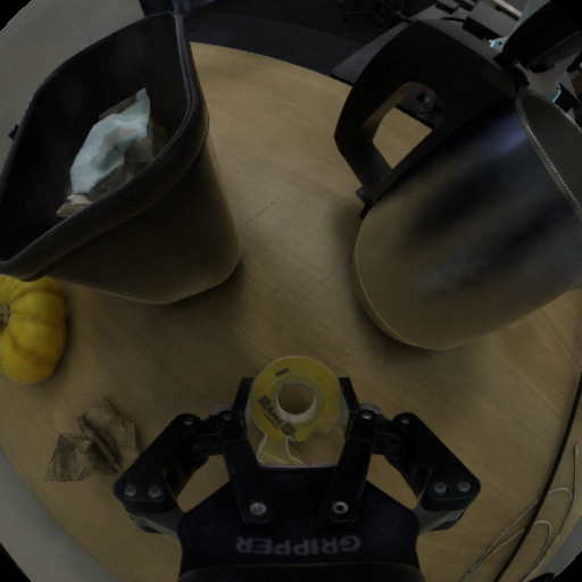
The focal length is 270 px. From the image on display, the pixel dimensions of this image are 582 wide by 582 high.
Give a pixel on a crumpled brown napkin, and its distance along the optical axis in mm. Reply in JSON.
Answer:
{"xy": [99, 427], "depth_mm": 183}

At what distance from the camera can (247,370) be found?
215 millimetres

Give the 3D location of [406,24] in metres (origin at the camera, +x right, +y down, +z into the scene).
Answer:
(0.298, -0.689, 0.402)

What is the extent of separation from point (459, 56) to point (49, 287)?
351 mm

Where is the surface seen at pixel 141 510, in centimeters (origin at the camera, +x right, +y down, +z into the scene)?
(-5.4, 8.0, 6.4)

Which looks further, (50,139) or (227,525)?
(50,139)

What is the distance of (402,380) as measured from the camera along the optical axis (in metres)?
0.212

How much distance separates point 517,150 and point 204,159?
121 mm

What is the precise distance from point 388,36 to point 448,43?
583 millimetres

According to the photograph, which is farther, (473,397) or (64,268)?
(473,397)

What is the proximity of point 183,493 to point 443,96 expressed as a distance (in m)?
0.345

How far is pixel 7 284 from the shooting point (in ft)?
0.539

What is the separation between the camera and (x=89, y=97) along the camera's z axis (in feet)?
0.461

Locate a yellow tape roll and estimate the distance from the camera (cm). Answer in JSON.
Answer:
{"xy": [268, 384], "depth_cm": 15.3}

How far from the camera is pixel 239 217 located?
244 millimetres

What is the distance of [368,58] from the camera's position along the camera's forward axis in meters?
0.357

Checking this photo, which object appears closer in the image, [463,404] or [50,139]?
[50,139]

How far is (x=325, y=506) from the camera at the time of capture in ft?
0.214

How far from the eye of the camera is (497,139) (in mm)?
68

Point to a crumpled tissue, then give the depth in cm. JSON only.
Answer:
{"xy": [104, 172], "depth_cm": 12.8}
